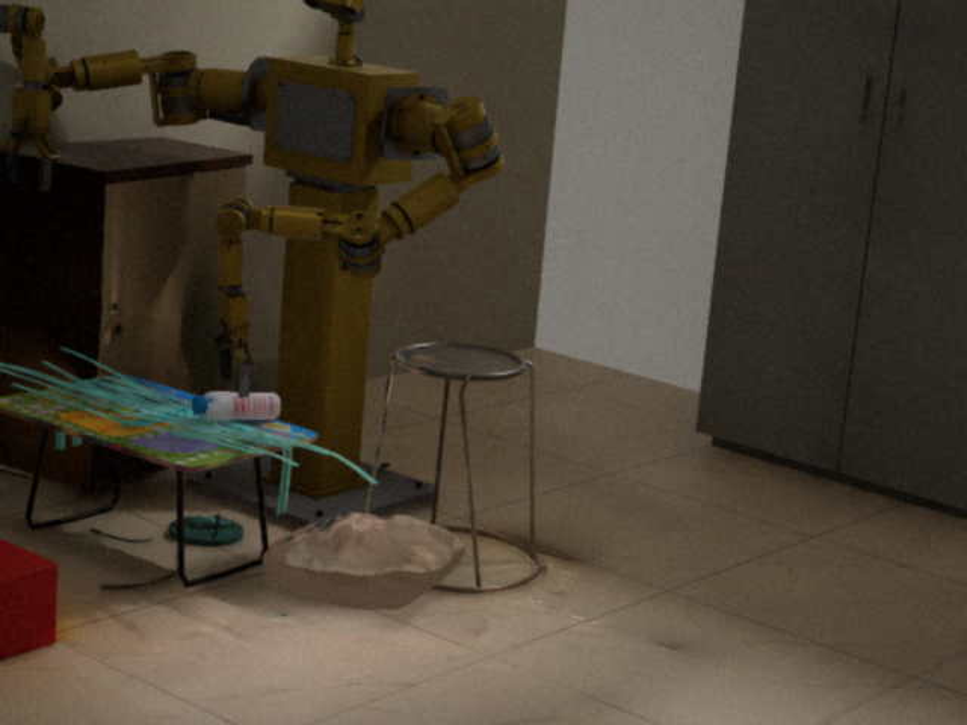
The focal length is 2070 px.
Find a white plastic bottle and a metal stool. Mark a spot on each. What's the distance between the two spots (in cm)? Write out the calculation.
White plastic bottle: at (228, 408), depth ≈ 439.7 cm
Metal stool: at (457, 357), depth ≈ 451.5 cm
Offset in the image plane ≈ 49.5 cm
Depth offset = 451.5 - 439.7 = 11.8 cm
Total distance = sqrt(offset in the image plane^2 + depth offset^2) = sqrt(49.5^2 + 11.8^2) = 50.9 cm
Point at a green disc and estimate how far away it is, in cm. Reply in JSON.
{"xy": [218, 532], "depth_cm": 458.4}
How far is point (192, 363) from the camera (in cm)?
506.3
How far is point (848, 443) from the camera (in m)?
5.343
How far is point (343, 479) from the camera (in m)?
4.921
